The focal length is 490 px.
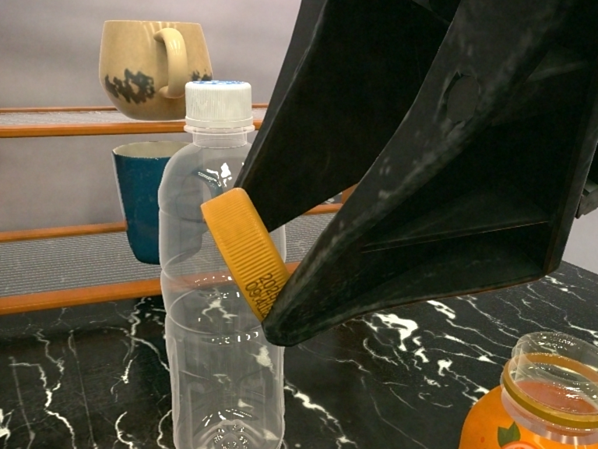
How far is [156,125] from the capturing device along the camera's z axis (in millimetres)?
432

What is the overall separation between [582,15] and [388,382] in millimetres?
316

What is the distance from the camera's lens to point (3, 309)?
0.40 m

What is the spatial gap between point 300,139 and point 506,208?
63 millimetres

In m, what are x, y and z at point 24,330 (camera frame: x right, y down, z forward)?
(-0.227, 0.088, 0.410)

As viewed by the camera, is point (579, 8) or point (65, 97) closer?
point (579, 8)

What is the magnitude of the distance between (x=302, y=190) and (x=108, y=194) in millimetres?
524

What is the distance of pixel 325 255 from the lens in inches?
4.55

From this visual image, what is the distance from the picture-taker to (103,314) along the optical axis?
437mm

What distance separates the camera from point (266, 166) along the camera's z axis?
0.15 metres

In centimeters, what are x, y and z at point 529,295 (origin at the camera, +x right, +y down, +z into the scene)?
(22.7, 7.0, 48.7)

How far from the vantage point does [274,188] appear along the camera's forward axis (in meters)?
0.16

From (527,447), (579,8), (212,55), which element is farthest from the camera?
(212,55)

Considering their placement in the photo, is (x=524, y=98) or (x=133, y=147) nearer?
(x=524, y=98)

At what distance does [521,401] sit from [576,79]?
14.2cm

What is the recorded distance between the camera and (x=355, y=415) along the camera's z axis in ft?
1.07

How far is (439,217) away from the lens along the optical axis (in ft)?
0.40
